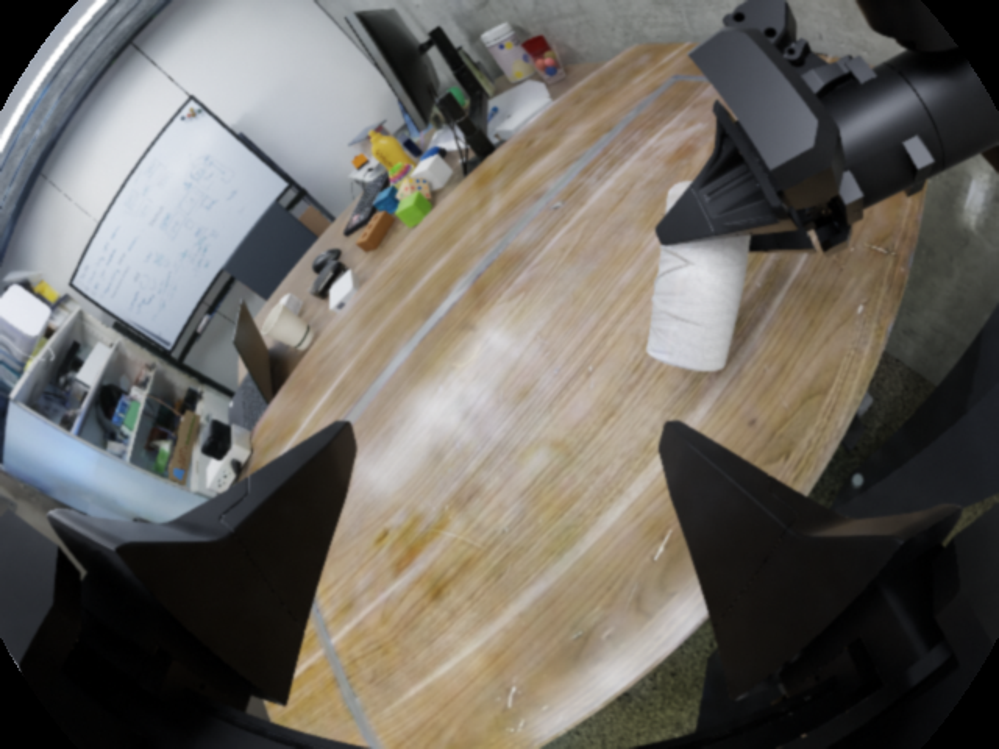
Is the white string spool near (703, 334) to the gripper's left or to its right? Right, judging by the image.
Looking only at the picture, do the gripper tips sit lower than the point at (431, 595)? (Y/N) N.
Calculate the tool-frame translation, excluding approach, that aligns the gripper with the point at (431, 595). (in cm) The gripper should go 6.8cm left and 27.9cm down.
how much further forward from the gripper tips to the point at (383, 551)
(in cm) 16.9cm more.
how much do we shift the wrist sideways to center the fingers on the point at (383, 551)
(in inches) 5.2in left, more or less.
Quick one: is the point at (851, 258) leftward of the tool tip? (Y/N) N.
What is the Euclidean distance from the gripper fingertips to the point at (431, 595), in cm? roughly 30.8cm
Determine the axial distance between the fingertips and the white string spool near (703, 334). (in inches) Approximately 3.3in.
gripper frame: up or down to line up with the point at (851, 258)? Move the gripper up.
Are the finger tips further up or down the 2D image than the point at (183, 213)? The finger tips are further down in the 2D image.
